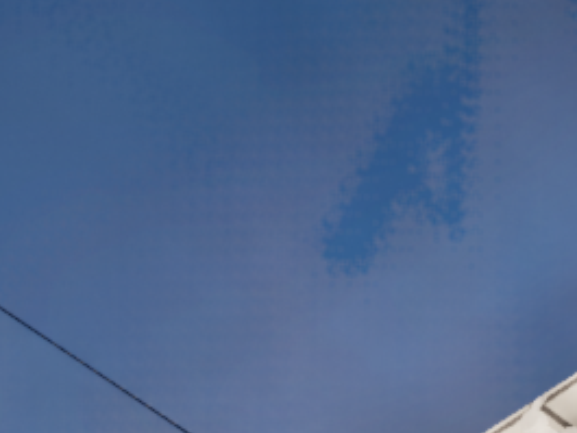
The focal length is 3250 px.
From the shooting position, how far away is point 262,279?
1.867m

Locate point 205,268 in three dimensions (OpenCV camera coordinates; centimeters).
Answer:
(-4.7, 3.0, 185.6)

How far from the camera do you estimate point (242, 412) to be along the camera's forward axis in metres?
1.944

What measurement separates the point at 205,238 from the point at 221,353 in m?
0.096

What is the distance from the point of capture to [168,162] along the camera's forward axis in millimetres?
1796

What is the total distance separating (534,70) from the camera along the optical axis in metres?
1.777

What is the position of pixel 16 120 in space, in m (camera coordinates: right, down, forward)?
(-0.148, -0.052, 1.763)

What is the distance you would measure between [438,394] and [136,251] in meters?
0.225

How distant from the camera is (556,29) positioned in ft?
5.767

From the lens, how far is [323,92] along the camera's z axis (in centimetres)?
177.2

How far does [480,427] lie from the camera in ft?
6.478

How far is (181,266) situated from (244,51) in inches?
6.44

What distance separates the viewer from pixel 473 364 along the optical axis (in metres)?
1.935

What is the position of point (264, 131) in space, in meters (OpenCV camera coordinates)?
(-0.013, -0.047, 1.787)

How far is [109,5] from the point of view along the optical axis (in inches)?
67.46
